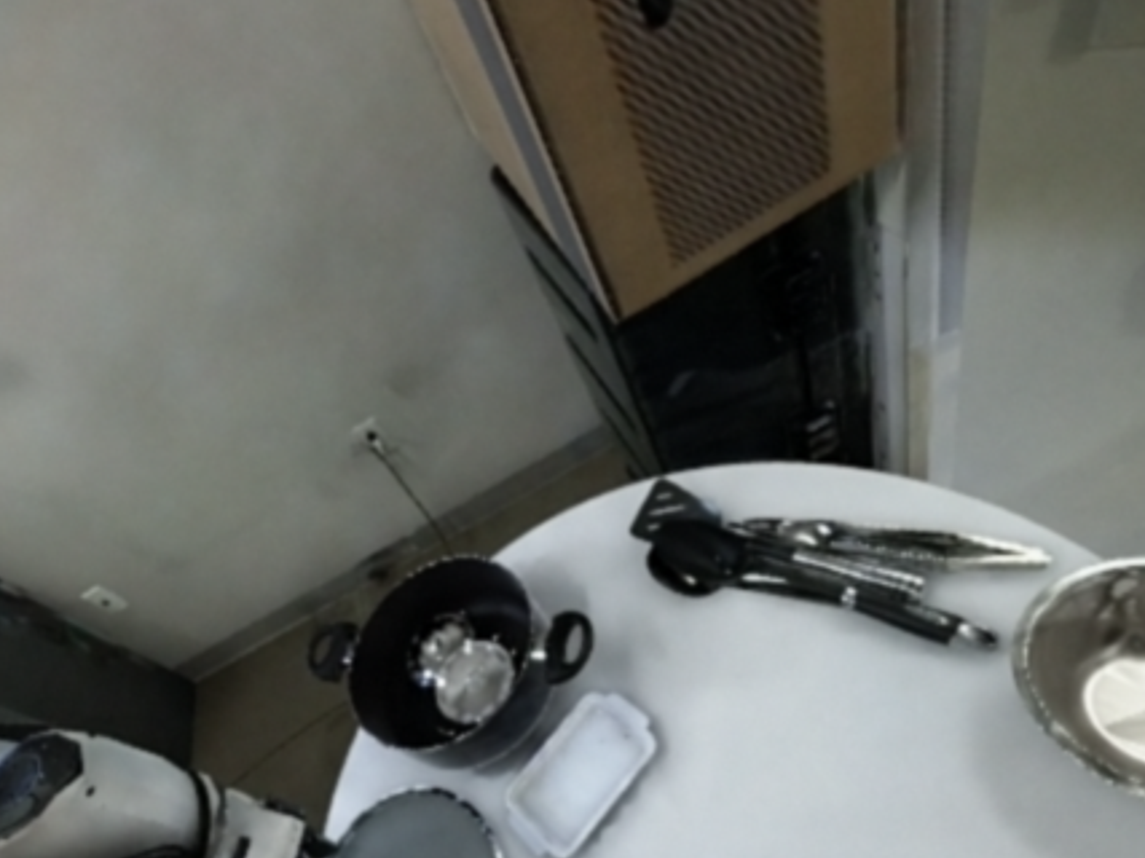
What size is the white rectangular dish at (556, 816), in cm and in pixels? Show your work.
True size ~ 18.1 cm
Edges: (524, 841), (633, 705)
Size in the image = sqrt((633 - 524)**2 + (841 - 705)**2) = 174 px
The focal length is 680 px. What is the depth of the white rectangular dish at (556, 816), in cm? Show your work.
Depth = focal length * true size / size in the image = 680 * 18.1 / 174 = 70.7 cm
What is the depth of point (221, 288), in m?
1.41
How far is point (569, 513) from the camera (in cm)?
94.6
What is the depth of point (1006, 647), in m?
0.62
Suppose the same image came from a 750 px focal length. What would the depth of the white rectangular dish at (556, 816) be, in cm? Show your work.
Depth = focal length * true size / size in the image = 750 * 18.1 / 174 = 78.0 cm
